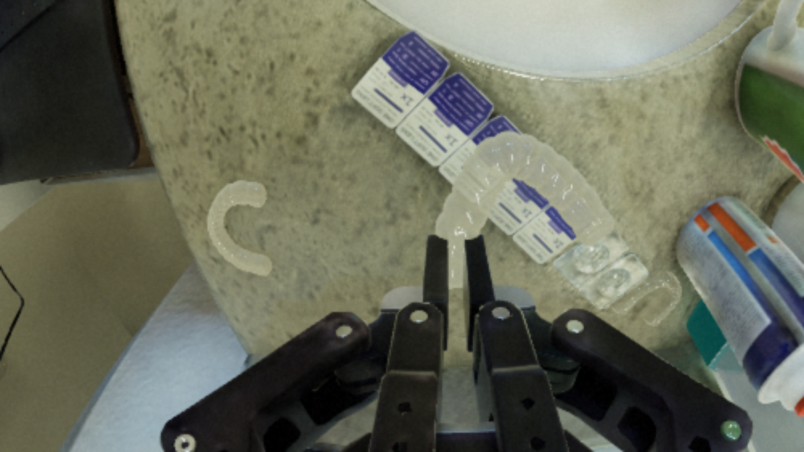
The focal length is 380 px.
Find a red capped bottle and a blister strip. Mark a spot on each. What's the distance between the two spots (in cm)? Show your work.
Red capped bottle: at (793, 335), depth ~ 11.3 cm
Blister strip: at (423, 68), depth ~ 17.3 cm
Difference across the image ~ 21.1 cm
Depth difference = 17.3 - 11.3 = 6.0 cm
Straight-line distance = sqrt(difference across the image**2 + depth difference**2) = sqrt(21.1**2 + 6.0**2) = 21.9 cm
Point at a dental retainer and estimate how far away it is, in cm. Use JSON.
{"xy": [544, 171], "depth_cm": 12.3}
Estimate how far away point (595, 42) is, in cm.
22.6
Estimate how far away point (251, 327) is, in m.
0.283
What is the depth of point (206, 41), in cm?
17.2
